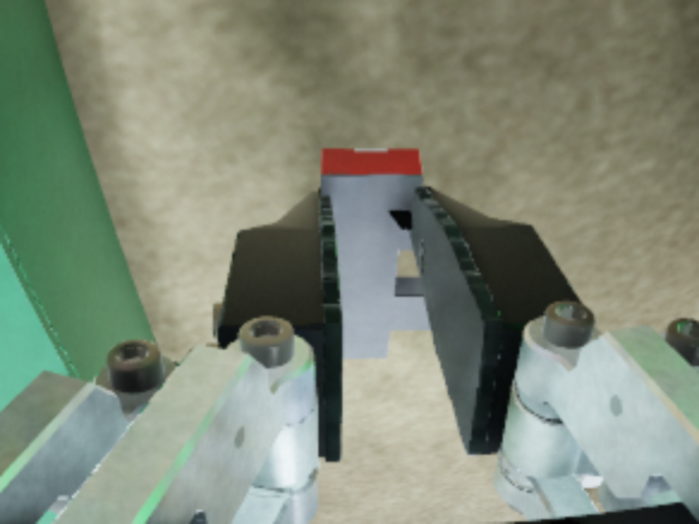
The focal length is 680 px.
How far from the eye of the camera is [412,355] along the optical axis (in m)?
0.245

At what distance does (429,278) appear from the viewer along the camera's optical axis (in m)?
0.109

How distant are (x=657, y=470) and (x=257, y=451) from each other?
0.034m

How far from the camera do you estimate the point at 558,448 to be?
0.231 ft

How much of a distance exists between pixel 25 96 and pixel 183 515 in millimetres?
116

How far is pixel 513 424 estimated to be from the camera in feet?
0.240

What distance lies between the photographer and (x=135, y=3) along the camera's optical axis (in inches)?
5.64

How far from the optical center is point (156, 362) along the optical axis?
0.199 ft

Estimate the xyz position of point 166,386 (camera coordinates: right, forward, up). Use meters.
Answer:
(-0.014, 0.051, -0.010)

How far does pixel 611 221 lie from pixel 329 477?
7.17 inches

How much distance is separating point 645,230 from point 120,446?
0.653 ft

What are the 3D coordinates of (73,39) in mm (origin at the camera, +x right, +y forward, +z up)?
(-66, 148, 53)

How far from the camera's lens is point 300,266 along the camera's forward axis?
8.7 cm

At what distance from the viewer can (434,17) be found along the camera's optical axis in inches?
5.97

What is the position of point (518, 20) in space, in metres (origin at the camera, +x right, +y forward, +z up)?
(0.041, 0.153, 0.058)

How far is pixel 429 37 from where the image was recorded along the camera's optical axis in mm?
155
